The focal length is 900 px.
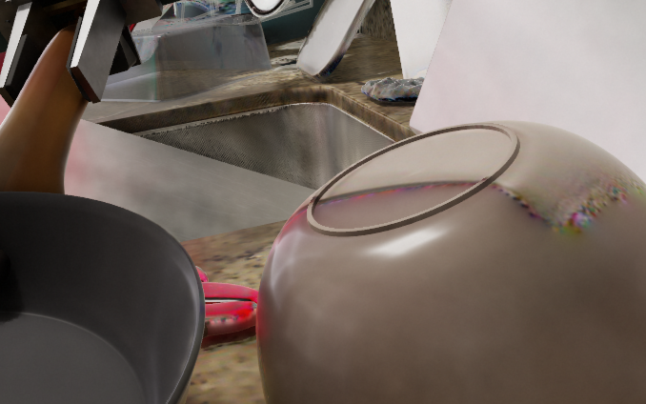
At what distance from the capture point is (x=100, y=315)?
12.64 inches

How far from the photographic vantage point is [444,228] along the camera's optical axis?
243 millimetres

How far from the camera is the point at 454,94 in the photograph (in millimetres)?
585

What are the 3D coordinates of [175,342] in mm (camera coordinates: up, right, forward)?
(-42, -45, 271)

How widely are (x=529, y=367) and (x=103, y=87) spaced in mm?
285

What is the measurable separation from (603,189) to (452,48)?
0.37m

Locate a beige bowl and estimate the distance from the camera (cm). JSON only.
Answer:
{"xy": [475, 359], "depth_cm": 23.0}

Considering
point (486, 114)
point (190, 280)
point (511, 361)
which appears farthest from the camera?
point (486, 114)

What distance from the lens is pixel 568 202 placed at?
245mm

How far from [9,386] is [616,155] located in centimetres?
27.1

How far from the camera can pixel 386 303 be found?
0.782 ft

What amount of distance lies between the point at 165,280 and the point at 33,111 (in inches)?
6.37

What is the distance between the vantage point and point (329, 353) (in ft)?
0.81

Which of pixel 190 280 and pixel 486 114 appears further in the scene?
pixel 486 114

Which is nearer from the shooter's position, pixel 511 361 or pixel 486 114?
pixel 511 361

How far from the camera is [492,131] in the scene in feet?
0.95

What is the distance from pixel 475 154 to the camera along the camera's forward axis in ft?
0.91

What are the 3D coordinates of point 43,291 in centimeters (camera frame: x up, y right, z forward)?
(-3.4, -10.6, 33.9)
